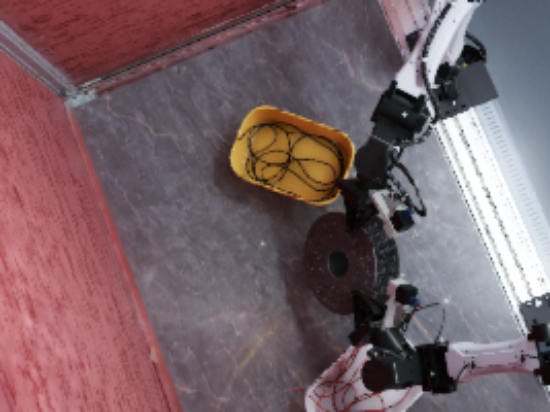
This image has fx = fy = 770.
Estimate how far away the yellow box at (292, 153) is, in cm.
159.7
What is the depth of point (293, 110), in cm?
166.3
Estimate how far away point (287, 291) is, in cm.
161.6
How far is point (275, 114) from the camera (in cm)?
162.0
